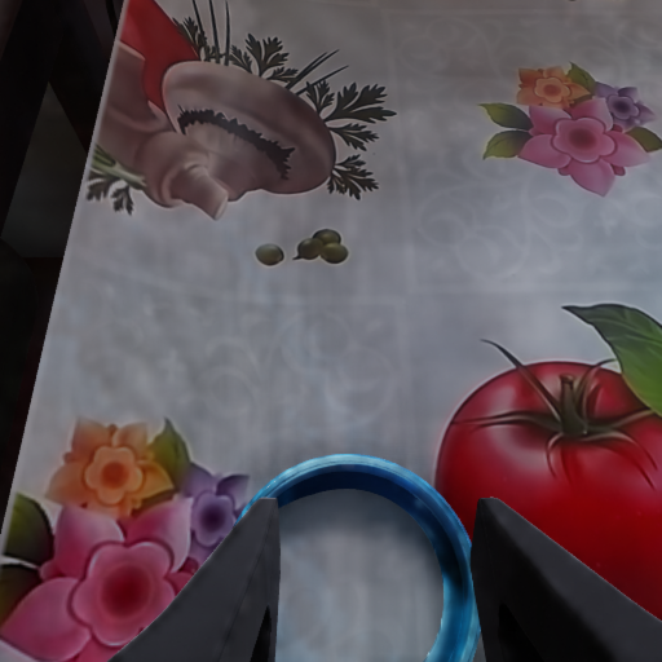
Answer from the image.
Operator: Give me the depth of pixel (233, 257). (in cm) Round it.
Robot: Approx. 16 cm.
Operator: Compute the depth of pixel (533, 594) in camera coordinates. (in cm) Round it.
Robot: Approx. 6 cm.
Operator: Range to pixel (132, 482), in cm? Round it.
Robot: Approx. 13 cm.
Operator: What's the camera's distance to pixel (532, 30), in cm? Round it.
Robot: Approx. 21 cm.
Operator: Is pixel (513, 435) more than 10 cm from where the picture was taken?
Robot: Yes.
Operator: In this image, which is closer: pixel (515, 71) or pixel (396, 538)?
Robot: Pixel (396, 538).
